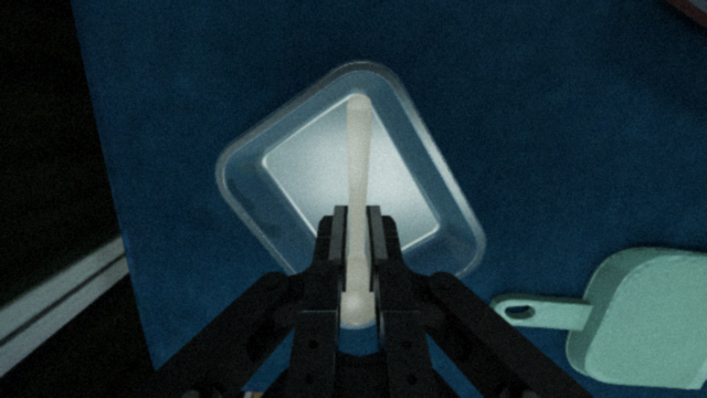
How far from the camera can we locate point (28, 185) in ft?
0.808

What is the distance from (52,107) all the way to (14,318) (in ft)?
0.598

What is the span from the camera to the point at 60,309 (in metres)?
0.265

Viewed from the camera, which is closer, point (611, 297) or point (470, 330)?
point (470, 330)

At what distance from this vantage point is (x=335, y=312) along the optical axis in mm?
92

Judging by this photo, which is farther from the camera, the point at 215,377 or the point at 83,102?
the point at 83,102

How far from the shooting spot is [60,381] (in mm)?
271

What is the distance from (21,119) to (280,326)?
0.983ft

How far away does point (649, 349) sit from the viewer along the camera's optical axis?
239mm

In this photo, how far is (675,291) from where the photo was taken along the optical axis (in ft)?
0.721

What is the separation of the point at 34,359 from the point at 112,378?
0.099m

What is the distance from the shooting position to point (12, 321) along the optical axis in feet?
0.755

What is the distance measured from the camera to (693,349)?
0.796ft

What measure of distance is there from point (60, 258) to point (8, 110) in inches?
5.30

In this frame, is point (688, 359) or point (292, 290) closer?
point (292, 290)

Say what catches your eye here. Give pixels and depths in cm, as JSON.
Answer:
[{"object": "light green dustpan", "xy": [620, 306], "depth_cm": 22.1}]

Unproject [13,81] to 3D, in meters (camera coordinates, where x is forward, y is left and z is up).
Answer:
(0.235, 0.274, 0.095)

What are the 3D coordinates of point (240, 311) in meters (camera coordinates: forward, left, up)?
(0.096, 0.037, -0.037)
